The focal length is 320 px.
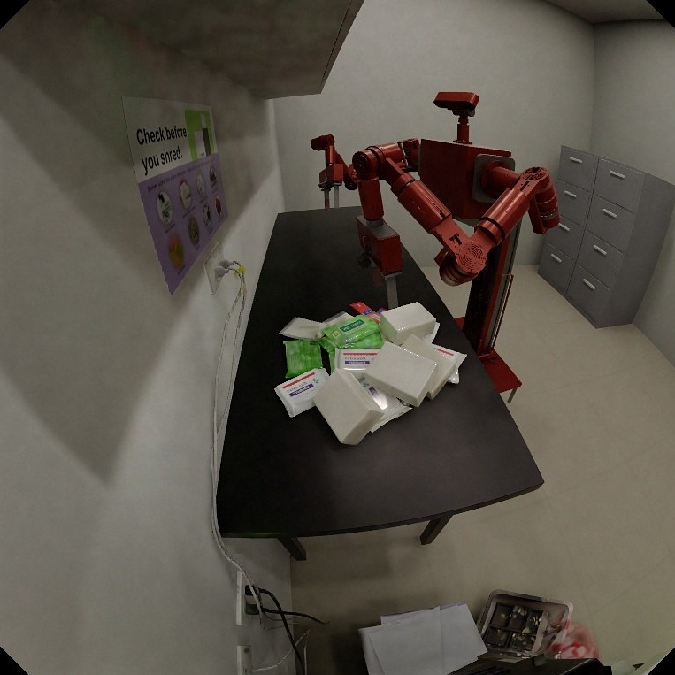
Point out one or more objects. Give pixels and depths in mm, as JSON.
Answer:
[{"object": "white flat packet", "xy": [298, 327], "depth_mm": 846}, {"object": "paper sheet", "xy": [450, 633], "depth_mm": 550}, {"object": "rectangular container", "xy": [555, 620], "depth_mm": 598}, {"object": "white rectangular block", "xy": [336, 405], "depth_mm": 571}]

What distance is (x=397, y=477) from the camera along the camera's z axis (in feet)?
1.665

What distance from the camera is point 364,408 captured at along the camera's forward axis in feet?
1.731

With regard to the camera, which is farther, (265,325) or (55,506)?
(265,325)

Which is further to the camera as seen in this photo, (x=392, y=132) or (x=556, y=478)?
(x=392, y=132)

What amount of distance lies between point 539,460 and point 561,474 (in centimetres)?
13.9

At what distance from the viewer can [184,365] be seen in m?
0.452

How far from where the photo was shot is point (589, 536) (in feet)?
2.792

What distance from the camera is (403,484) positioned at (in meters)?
0.495

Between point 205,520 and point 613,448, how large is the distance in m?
1.860

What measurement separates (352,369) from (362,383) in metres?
0.044

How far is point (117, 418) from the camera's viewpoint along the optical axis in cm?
26.4

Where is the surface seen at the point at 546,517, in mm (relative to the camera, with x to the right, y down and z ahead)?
(890, 765, 983)

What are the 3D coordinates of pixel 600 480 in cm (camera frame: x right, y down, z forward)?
(127.4, 69.4, 103.9)

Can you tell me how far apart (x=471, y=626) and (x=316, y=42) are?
58.76 inches

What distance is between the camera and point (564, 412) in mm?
1394

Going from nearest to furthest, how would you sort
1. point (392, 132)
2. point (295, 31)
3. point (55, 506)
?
point (55, 506), point (295, 31), point (392, 132)

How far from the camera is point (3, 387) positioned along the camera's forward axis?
0.126m
